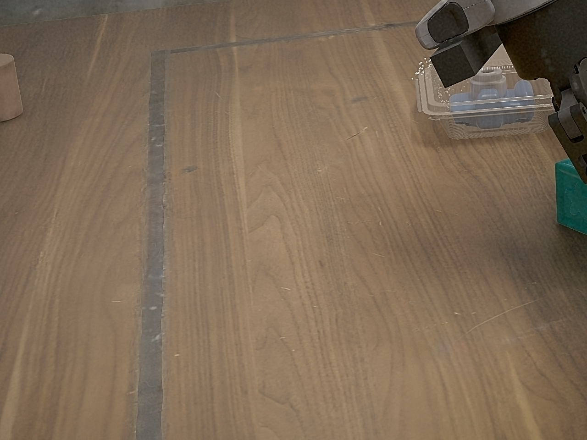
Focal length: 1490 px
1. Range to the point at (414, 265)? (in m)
1.2
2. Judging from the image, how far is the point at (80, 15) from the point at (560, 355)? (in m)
1.2
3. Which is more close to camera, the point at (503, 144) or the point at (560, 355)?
point at (560, 355)
